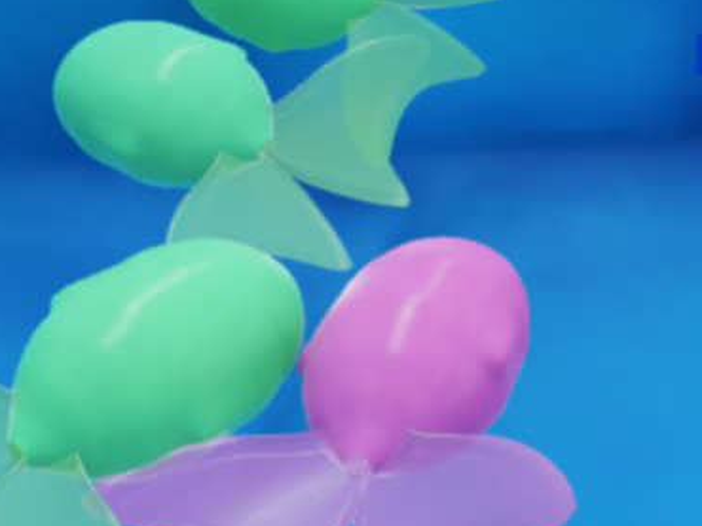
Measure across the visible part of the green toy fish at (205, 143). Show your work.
Real span: about 3.1 cm
Edges: (72, 136), (384, 153)
Span in the image = sqrt((384 - 72)^2 + (153 - 136)^2) = 312 px
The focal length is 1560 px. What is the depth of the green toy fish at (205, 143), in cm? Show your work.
Distance from the camera = focal length * real span / span in the image = 1560 * 3.1 / 312 = 15.5 cm
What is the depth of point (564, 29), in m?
0.209
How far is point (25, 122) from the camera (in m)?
0.199
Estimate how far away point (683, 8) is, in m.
0.213
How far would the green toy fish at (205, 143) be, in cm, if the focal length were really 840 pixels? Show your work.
Distance from the camera = focal length * real span / span in the image = 840 * 3.1 / 312 = 8.3 cm
